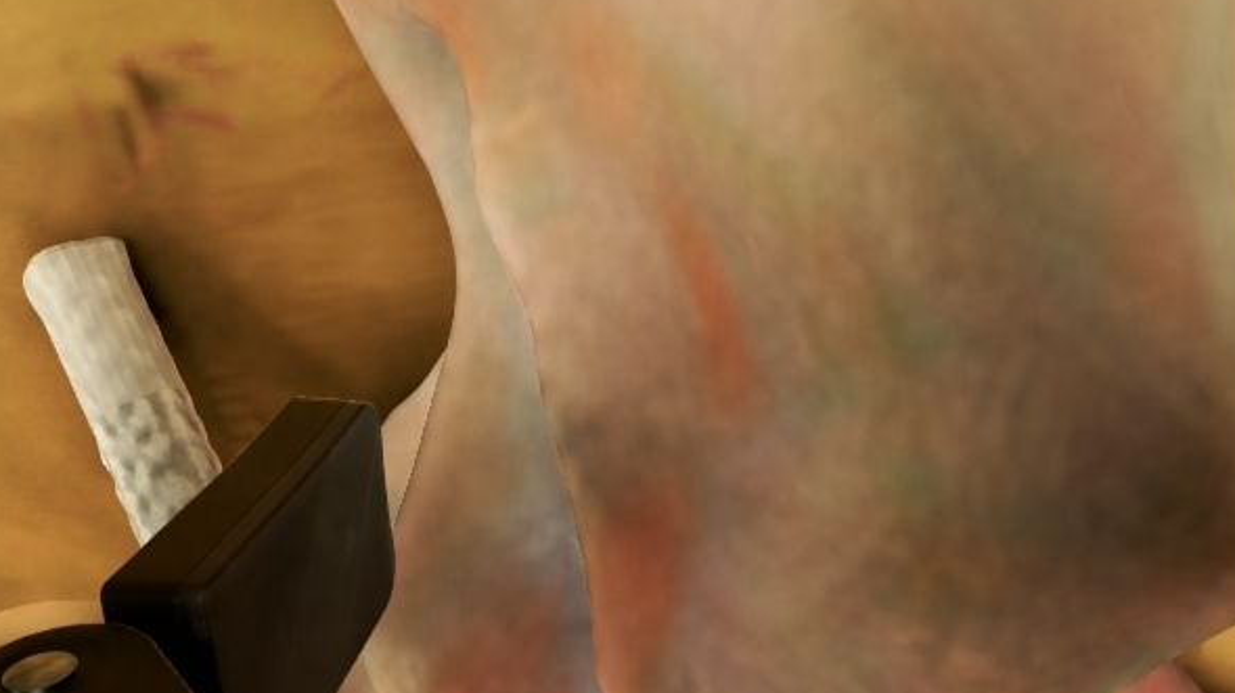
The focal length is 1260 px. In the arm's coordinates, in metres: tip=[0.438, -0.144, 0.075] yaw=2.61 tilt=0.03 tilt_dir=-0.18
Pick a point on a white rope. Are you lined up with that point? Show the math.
White rope: pixel (101, 365)
Where the gripper would land: (811, 283)
Offset right in the image ≈ -0.095 m
Offset up in the image ≈ -0.006 m
Image right, in the arm's axes = (cos(yaw), sin(yaw)) = (cos(2.61), sin(2.61)) = (-0.862, 0.507)
Image up, in the arm's axes = (-sin(yaw), cos(yaw)) = (-0.507, -0.862)
Move = offset right · image right + offset up · image up = -0.095 · (-0.862, 0.507) + (-0.006) · (-0.507, -0.862) = (0.085, -0.043) m
Goal = tip + move = (0.438, -0.144) + (0.085, -0.043) = (0.523, -0.187) m
Length of the move = √(0.085² + (-0.043)²) = 0.095 m
Lined up (within 0.02 m)? 0.095 ≥ 0.02, so no
